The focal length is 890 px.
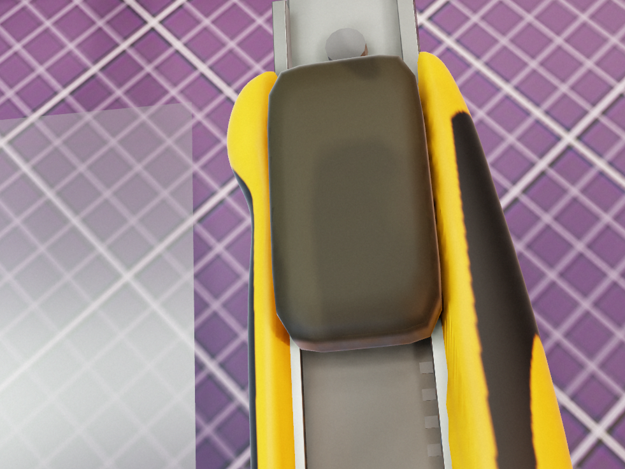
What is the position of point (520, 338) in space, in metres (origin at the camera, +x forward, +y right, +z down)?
(0.105, 0.025, 0.012)

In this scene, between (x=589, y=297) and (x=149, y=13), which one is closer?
(x=589, y=297)

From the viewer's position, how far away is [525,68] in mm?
226

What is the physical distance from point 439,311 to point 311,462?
0.079 ft

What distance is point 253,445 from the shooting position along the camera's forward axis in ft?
0.357

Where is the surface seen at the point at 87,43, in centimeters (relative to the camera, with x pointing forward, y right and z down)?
(23.7, -5.9, -5.0)

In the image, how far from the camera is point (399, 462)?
0.353ft

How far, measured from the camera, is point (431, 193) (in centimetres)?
11.0

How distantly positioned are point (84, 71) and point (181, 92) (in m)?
0.027

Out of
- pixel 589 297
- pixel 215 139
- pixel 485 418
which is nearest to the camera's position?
pixel 485 418

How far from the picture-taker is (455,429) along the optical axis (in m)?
0.105

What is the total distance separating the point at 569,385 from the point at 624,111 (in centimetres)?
7.1

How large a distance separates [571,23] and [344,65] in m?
0.134

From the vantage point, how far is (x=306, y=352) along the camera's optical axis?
4.50 inches

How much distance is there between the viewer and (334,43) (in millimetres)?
129

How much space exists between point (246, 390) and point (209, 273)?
2.9cm

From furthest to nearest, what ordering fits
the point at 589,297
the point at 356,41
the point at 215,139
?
1. the point at 215,139
2. the point at 589,297
3. the point at 356,41

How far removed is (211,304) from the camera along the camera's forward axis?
0.686 feet

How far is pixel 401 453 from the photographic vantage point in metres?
0.108

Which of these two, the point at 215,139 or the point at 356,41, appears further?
the point at 215,139

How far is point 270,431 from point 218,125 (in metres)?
0.130

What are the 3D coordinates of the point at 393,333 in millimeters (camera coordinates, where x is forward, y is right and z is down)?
(105, 10, 12)
